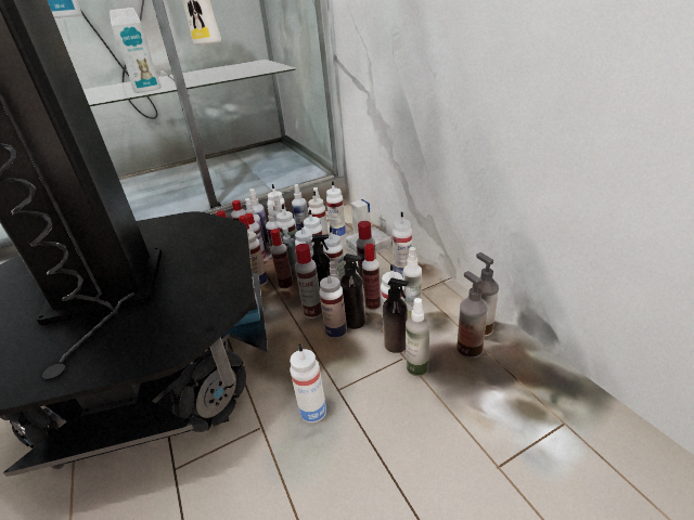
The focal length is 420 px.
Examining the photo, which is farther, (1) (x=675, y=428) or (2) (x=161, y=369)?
(1) (x=675, y=428)

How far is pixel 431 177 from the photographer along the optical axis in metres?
1.068

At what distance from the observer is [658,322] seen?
0.663 metres

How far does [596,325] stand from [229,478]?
0.699 metres

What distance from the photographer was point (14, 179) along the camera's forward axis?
560mm

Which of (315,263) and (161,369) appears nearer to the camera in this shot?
(161,369)

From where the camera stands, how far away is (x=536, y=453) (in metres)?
0.709

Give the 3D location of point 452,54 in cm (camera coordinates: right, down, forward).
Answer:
(21.6, -41.9, 86.7)

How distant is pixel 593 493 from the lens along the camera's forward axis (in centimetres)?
64.8

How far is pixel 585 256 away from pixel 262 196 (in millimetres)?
963

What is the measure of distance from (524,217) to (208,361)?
0.651m

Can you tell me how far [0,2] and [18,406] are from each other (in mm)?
493

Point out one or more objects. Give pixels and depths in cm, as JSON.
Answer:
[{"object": "teal label bottle", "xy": [140, 67], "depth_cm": 114.3}, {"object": "red topped bottle", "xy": [374, 273], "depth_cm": 99.2}, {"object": "pump bottle", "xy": [473, 342], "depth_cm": 86.8}, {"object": "white spray bottle", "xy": [421, 363], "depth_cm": 84.4}, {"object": "yellow label bottle", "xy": [203, 16], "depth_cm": 94.3}, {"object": "dark trigger bottle", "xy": [395, 335], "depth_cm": 89.3}]

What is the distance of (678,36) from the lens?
52.2 cm

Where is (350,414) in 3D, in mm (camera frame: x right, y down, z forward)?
(7, 292, 803)

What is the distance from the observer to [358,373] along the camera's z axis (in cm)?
88.6

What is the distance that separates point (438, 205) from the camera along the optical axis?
42.46 inches

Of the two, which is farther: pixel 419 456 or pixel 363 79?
pixel 363 79
